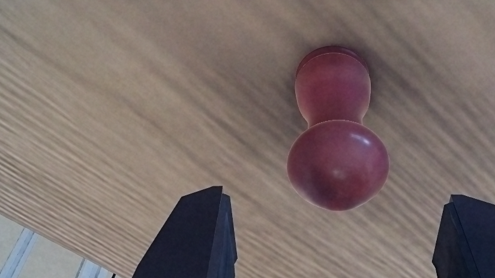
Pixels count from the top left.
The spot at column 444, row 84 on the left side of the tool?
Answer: no
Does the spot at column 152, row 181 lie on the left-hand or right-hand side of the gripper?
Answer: left
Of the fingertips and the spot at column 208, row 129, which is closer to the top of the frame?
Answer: the spot at column 208, row 129
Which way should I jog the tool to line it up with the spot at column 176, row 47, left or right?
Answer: left
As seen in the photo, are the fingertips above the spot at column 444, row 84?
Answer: no
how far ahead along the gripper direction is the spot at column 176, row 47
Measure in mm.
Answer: ~68 millimeters
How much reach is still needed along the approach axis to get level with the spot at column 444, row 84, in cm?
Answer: ~6.7 centimeters
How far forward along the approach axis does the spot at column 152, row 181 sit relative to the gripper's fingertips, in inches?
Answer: ~2.7 inches
